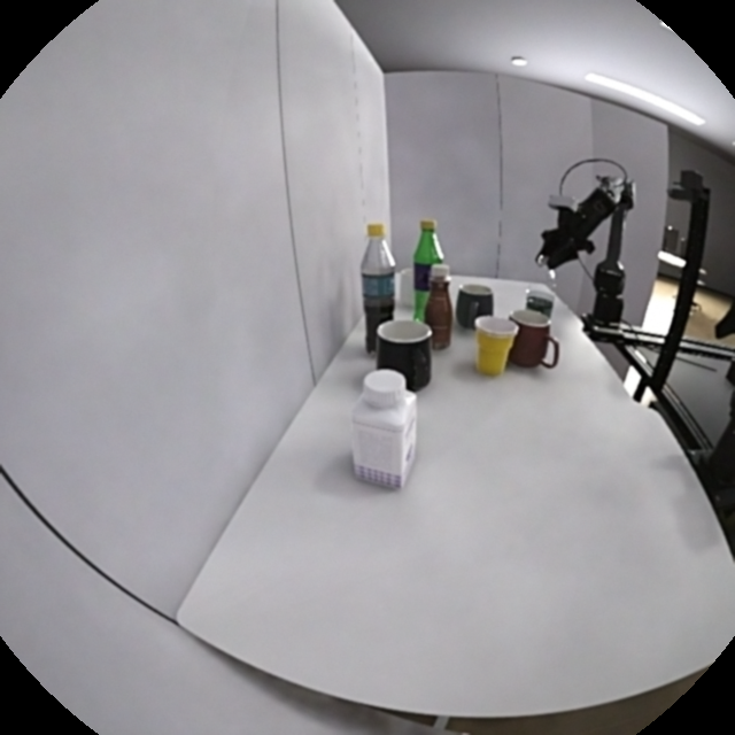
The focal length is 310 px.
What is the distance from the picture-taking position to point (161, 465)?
8.24 inches

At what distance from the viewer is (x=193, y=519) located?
0.797 ft

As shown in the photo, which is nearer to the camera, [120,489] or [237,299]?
[120,489]

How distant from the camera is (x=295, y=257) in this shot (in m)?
0.41

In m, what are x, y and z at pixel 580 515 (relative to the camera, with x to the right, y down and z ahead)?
(0.236, 0.164, 0.265)

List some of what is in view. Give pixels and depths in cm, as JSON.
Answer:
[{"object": "yellow cup", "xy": [498, 345], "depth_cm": 47.6}, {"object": "dark grey mug", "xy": [481, 303], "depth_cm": 64.0}, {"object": "brown bottle", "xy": [439, 291], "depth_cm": 54.5}, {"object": "clear water bottle", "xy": [540, 280], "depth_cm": 53.5}, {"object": "cola bottle", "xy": [376, 309], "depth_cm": 53.7}, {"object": "red mug", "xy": [534, 338], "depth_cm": 49.1}]

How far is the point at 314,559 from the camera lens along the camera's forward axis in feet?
0.85

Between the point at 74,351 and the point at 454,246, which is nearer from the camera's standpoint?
the point at 74,351

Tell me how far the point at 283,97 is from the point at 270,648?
1.988ft

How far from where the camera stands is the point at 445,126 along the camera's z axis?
852 mm

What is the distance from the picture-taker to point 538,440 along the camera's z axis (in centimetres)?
37.5

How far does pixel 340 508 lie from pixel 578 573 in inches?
10.20

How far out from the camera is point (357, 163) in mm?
636

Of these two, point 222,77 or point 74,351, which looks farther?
point 222,77

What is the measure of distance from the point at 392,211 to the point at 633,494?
3.639 ft

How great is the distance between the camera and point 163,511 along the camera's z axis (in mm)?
206

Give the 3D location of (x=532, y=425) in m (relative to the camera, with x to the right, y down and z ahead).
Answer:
(0.236, 0.083, 0.401)

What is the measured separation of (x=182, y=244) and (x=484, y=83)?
46.14 inches
